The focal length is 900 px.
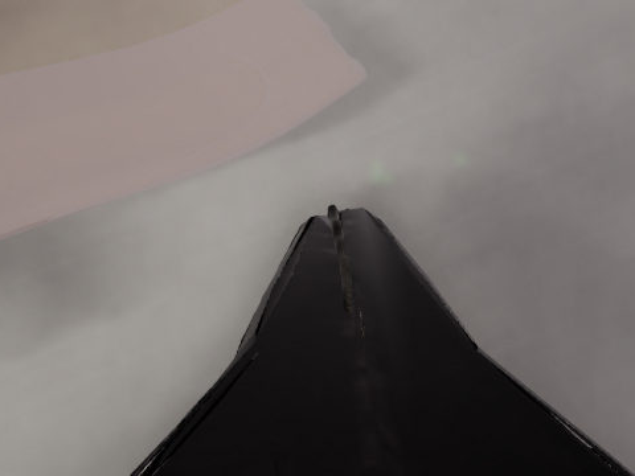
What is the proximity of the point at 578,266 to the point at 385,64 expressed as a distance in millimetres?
35

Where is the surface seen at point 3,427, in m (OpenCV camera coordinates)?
(-0.034, 0.020, 0.097)

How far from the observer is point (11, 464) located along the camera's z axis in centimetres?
9.6

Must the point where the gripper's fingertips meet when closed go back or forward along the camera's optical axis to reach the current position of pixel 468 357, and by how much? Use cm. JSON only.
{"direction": "back", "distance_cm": 3.6}

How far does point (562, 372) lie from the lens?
110mm

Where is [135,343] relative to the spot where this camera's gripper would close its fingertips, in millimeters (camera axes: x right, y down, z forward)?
(-23, 8, 12)

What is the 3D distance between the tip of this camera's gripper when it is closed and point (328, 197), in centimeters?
2.1

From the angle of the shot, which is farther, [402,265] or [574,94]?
[574,94]

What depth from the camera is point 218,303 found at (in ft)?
0.339

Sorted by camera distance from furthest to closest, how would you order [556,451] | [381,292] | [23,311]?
1. [23,311]
2. [381,292]
3. [556,451]

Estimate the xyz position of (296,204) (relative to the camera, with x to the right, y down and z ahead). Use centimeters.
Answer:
(-0.2, -0.4, 10.7)

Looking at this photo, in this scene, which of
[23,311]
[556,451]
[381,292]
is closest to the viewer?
[556,451]

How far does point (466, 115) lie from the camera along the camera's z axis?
0.113m

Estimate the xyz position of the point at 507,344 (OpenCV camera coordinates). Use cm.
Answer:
(2.3, 1.3, 10.9)

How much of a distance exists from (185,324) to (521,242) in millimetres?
42

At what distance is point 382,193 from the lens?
0.358ft

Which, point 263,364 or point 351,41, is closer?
point 263,364

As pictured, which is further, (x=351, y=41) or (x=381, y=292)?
(x=351, y=41)

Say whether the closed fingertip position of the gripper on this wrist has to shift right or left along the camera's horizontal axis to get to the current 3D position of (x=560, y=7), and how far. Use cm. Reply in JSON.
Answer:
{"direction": "right", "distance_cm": 2.9}

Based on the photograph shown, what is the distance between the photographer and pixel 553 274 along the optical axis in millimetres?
112

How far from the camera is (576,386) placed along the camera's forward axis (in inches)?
4.35

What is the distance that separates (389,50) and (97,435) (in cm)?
5.7

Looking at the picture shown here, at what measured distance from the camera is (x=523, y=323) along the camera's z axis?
0.110 meters

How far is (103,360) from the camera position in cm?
10.0

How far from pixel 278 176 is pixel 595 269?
41mm
